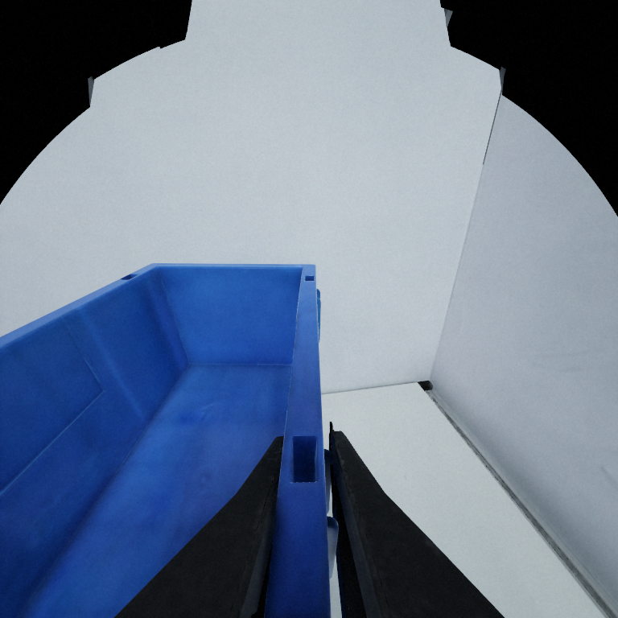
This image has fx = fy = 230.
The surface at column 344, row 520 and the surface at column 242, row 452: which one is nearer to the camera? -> The surface at column 344, row 520 is closer to the camera.
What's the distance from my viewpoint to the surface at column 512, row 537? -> Maybe 30.1 cm.
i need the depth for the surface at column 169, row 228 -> I'd estimate 35.5 cm.
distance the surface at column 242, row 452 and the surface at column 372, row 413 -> That's roughly 38.1 cm.
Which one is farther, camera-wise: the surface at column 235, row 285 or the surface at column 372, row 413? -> It's the surface at column 372, row 413.
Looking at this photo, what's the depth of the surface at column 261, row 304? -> 21.9 cm or so.
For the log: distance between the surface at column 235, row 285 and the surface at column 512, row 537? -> The distance is about 47.1 cm.
